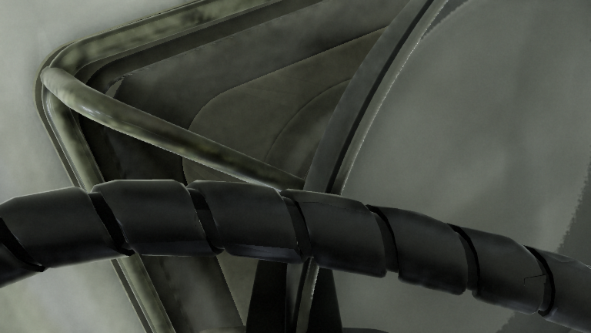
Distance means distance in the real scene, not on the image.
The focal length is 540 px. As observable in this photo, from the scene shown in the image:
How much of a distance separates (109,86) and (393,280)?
0.10m

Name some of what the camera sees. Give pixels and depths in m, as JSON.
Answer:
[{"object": "grate", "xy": [75, 93], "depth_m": 0.124}]

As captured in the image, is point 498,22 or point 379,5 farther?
point 379,5

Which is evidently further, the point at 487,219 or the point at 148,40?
the point at 487,219

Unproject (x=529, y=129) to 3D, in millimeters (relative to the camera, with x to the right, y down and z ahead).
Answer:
(75, -12, 174)

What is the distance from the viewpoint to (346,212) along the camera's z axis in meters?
0.08

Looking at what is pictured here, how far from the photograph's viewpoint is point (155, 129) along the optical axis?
0.13 metres

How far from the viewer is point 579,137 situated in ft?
0.61

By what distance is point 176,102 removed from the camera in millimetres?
183

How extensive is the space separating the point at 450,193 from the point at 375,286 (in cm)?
3.6

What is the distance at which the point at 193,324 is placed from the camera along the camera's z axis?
0.656 feet

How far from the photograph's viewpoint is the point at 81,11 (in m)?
0.15

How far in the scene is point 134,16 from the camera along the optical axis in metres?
0.16

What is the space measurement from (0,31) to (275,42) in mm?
84

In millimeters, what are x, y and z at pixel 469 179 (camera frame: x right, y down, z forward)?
(54, 4, 168)

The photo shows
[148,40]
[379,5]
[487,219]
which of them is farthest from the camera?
[379,5]

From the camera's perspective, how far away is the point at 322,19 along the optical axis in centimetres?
19.3

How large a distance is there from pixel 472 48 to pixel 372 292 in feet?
0.25
